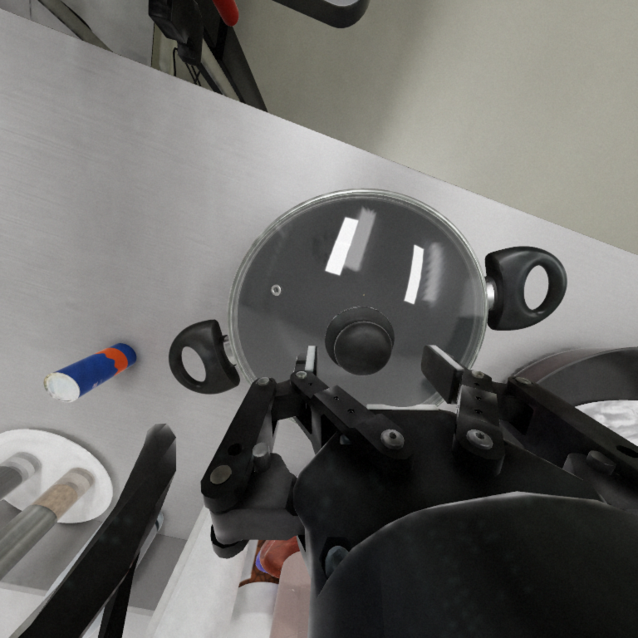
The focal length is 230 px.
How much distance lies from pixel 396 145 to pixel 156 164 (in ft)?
3.683

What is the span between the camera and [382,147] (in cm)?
104.0

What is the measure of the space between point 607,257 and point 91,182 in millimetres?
671

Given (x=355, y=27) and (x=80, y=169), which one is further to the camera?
(x=355, y=27)

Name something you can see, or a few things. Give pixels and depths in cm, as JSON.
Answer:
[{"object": "small blue shaker", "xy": [97, 367], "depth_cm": 29.1}, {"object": "steel grinder", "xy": [72, 488], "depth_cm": 38.8}, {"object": "black pot", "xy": [511, 262], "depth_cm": 20.2}]

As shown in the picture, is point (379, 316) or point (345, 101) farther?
point (345, 101)

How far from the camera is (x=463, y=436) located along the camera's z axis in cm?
6.8

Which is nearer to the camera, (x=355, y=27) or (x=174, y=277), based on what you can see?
(x=174, y=277)

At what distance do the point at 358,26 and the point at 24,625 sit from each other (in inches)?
59.86

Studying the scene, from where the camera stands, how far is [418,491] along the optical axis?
61 mm

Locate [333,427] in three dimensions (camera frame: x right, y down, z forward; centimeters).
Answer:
(0.6, 4.7, 9.7)

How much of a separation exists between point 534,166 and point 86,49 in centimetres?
155.5

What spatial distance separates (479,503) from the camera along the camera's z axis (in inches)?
1.39

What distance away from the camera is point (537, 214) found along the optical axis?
1115mm

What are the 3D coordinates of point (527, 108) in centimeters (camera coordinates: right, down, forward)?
(91.3, -92.4, 99.1)

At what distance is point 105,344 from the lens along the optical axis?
345mm

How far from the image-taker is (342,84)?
97.4 centimetres

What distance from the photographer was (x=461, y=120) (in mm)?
1007
